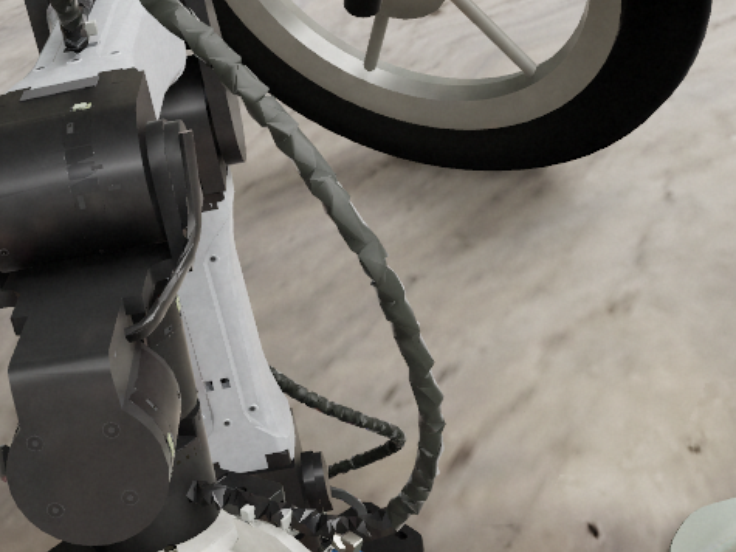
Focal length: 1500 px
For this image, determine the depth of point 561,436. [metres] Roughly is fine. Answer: 1.14
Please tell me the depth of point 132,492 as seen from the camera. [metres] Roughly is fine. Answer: 0.51
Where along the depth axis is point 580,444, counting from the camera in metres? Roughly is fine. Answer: 1.13
